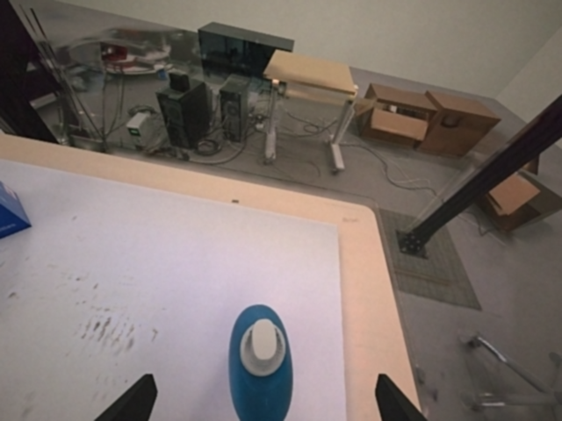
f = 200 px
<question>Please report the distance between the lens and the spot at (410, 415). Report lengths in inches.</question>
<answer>2.7 inches</answer>
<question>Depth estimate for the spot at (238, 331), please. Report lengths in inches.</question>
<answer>6.7 inches</answer>
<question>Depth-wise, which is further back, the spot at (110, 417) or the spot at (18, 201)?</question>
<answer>The spot at (18, 201)</answer>
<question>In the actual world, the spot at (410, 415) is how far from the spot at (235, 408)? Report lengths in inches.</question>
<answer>5.4 inches</answer>
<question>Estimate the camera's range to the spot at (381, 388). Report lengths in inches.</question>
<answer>3.4 inches</answer>
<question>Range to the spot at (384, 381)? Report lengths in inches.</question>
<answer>3.3 inches</answer>
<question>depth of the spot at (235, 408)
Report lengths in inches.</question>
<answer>6.0 inches</answer>
